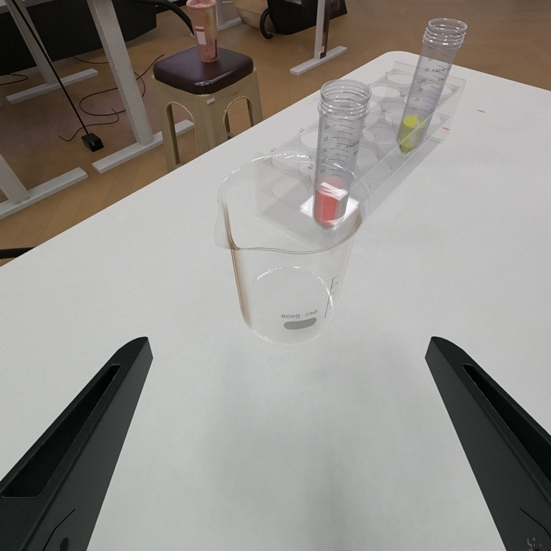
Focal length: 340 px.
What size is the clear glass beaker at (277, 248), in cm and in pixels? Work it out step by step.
Physical size ≈ 11.4 cm
Edges: (250, 329), (309, 155)
Size in pixels = sqrt((309 - 250)^2 + (329 - 155)^2) = 184 px
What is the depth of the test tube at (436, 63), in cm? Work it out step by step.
Physical size ≈ 2.8 cm
Edges: (419, 57), (450, 69)
Size in pixels = sqrt((450 - 419)^2 + (69 - 57)^2) = 33 px
Depth = focal length * physical size / size in pixels = 340 * 2.8 / 33 = 28.8 cm
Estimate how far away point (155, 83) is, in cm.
117.2
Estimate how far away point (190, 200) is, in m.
0.325
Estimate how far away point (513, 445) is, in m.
0.076
